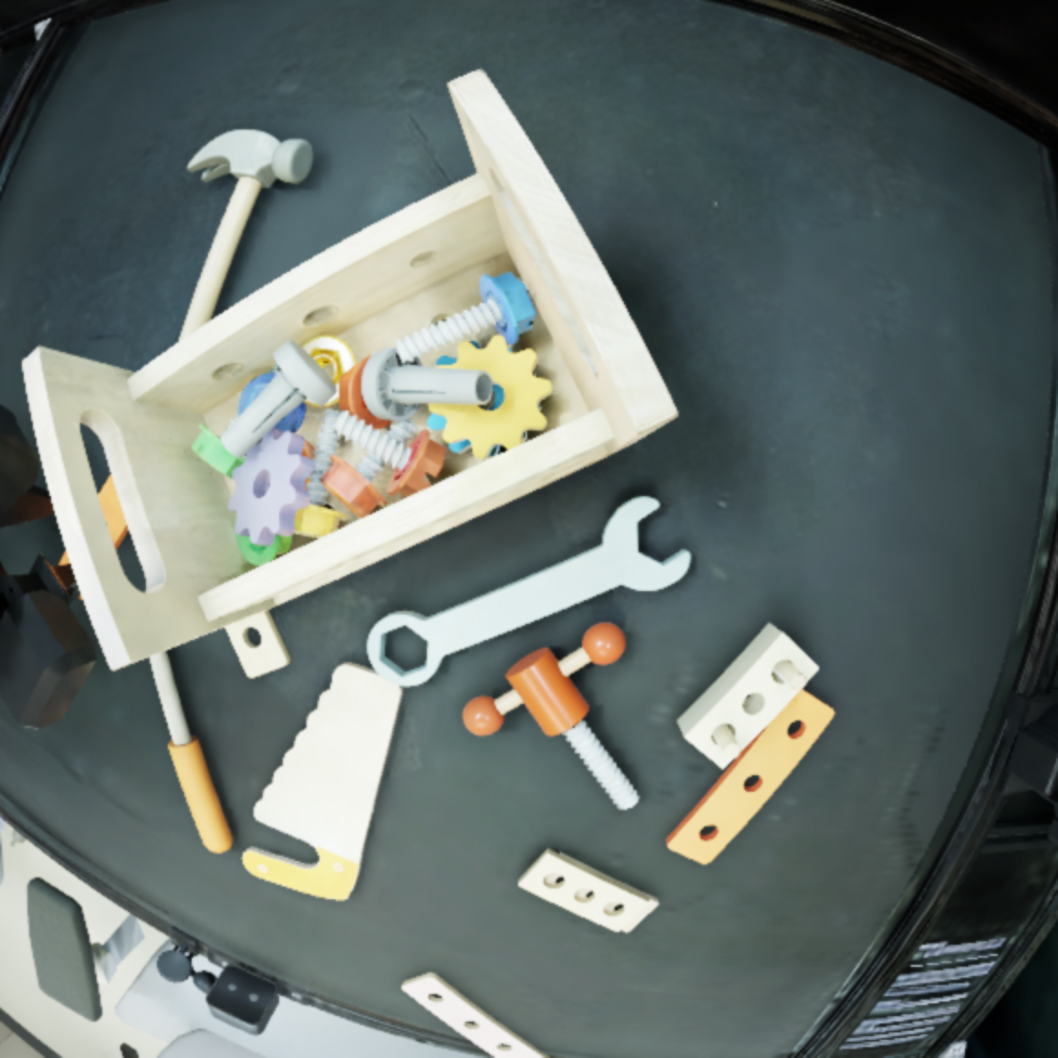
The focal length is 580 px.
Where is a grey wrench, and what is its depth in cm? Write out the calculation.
Pixel: (621, 564)
Edge pixels: (377, 672), (638, 548)
Span in the image = √((638 - 377)² + (672 - 548)²) = 289 px
True span ≈ 14.1 cm
Distance from the camera = focal length × true span / span in the image = 580 × 14.1 / 289 = 28.3 cm
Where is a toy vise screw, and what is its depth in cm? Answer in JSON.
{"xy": [570, 708], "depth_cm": 24.9}
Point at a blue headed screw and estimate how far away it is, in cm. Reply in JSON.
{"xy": [520, 314], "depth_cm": 24.1}
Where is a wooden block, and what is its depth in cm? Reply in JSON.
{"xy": [560, 891], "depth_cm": 26.0}
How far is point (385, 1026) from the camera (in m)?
0.285
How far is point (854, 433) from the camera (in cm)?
25.4
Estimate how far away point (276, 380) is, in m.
0.241
